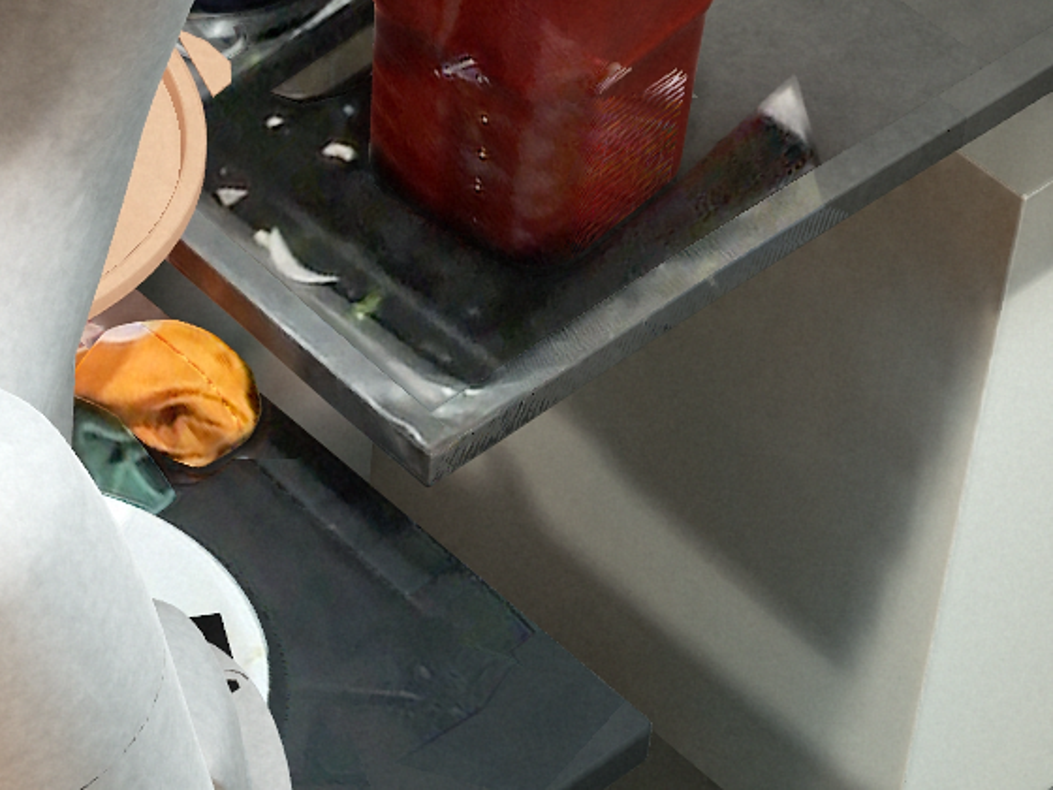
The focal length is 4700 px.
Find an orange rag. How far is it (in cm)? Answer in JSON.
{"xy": [128, 365], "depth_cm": 245.7}
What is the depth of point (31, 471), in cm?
133.1
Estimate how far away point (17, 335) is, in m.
1.715
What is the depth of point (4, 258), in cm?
170.6
